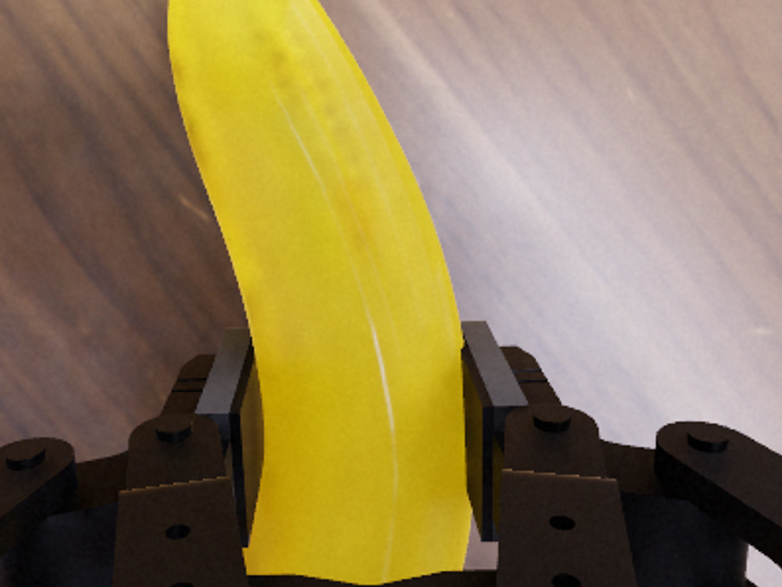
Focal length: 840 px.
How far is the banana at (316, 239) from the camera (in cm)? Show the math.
Real span ≈ 3.4 cm
Opposite edges: (228, 252), (433, 222)
Apparent span = √((433 − 228)² + (252 − 222)²) = 207 px
Depth = focal length × real span / apparent span = 840 × 3.4 / 207 = 13.8 cm
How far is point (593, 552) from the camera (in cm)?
7.8
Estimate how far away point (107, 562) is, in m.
0.107
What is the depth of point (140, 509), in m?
0.087
